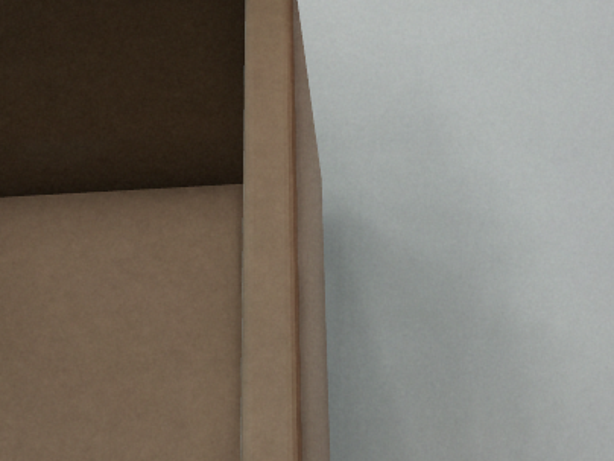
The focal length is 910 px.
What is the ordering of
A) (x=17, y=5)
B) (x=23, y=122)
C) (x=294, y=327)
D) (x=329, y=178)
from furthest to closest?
1. (x=329, y=178)
2. (x=23, y=122)
3. (x=17, y=5)
4. (x=294, y=327)

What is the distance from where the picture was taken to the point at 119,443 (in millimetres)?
154

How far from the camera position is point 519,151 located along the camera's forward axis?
0.182 m

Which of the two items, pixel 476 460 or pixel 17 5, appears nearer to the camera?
pixel 17 5

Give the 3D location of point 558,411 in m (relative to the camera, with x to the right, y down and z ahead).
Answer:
(0.044, 0.032, 0.158)

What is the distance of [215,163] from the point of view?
6.61 inches

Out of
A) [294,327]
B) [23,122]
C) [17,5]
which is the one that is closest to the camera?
[294,327]

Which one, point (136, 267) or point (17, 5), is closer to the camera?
point (17, 5)

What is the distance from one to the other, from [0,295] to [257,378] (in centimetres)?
8.9

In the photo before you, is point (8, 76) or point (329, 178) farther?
point (329, 178)

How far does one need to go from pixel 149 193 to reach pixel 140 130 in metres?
0.021

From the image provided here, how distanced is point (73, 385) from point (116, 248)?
2.7cm

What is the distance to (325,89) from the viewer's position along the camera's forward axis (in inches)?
7.59

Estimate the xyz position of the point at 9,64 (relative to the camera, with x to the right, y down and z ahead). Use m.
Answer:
(-0.045, -0.025, 0.141)

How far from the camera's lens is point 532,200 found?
0.177m

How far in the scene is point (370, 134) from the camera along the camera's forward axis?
0.187 m

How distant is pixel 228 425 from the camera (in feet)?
0.504

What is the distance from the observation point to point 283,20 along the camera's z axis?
117 millimetres

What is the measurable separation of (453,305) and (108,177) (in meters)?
0.069

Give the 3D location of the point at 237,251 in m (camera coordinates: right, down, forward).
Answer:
(-0.013, 0.004, 0.168)

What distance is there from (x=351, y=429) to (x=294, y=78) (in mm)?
71

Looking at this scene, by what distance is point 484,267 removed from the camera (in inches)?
6.76
